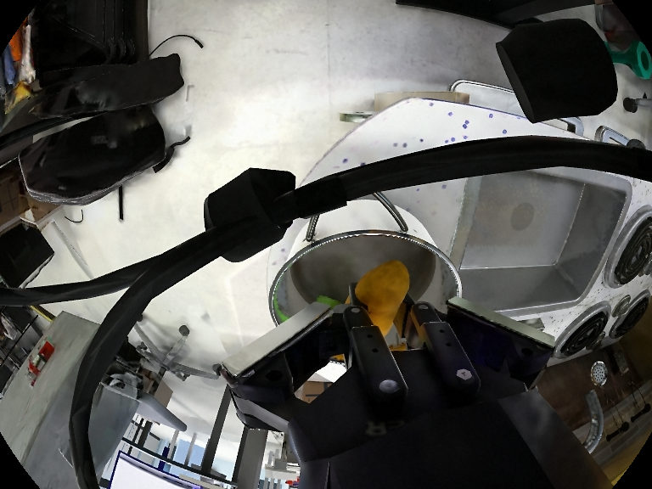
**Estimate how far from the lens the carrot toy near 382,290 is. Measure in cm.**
about 11.5 centimetres

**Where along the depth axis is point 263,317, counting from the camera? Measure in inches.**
about 44.2 inches

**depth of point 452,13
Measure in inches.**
about 17.3 inches

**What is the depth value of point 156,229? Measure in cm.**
about 90.5 centimetres

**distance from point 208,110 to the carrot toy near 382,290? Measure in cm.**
about 78.6 centimetres

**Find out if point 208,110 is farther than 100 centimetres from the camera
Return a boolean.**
false

